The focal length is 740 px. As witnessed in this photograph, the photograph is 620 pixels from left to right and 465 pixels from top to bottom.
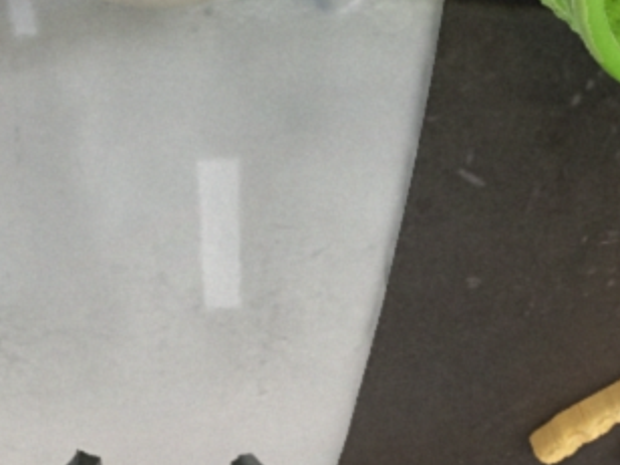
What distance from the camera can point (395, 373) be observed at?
0.749ft

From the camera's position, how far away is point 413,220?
7.42 inches

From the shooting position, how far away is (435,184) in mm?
182

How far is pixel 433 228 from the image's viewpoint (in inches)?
7.53

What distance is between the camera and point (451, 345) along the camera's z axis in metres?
0.224

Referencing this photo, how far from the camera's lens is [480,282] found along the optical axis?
0.680ft

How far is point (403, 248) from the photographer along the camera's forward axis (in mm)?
194
